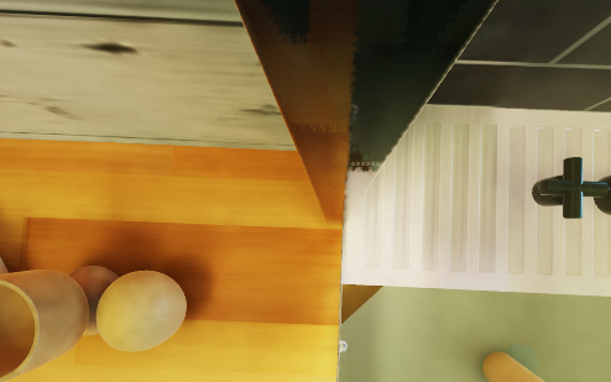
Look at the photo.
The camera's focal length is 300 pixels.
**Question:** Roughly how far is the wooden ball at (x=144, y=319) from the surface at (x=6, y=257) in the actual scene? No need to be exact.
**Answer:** Straight line: 12 centimetres.

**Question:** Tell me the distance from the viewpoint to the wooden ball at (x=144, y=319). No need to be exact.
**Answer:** Depth: 15 centimetres.

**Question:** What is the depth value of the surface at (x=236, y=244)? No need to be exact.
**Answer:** The depth is 19 centimetres.

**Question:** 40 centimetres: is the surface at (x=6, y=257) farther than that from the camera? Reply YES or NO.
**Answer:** NO

